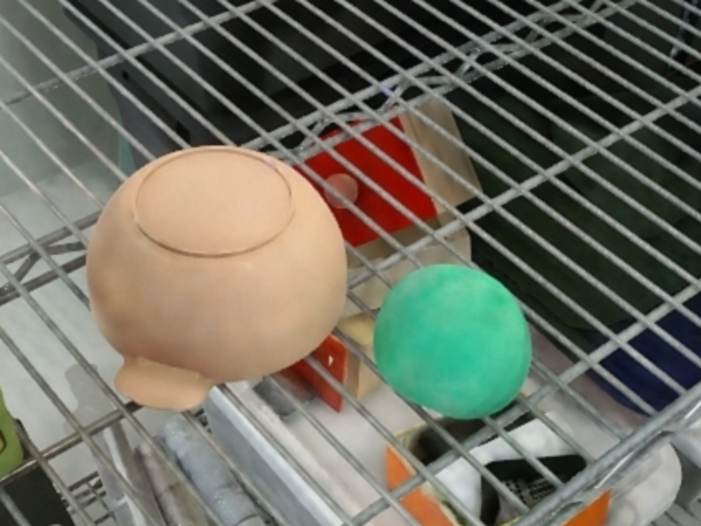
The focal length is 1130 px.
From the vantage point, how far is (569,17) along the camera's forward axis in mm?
749

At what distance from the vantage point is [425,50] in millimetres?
1270

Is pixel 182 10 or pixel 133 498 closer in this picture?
pixel 133 498

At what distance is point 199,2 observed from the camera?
1.117 metres

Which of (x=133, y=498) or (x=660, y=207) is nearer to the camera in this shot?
(x=133, y=498)

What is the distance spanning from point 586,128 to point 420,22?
0.340 meters

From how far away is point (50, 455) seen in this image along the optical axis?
0.469 meters

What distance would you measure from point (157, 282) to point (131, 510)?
0.644 meters

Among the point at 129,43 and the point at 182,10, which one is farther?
the point at 129,43

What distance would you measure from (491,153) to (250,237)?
0.702 m

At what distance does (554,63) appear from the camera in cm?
68.2

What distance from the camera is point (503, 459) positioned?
897 millimetres

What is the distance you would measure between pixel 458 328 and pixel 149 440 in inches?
5.41

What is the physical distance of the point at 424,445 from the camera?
93.9 centimetres

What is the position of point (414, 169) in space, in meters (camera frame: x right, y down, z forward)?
(0.048, -0.070, 0.849)

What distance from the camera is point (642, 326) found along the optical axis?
534mm

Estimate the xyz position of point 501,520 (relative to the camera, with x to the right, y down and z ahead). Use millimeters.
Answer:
(117, 199, 873)

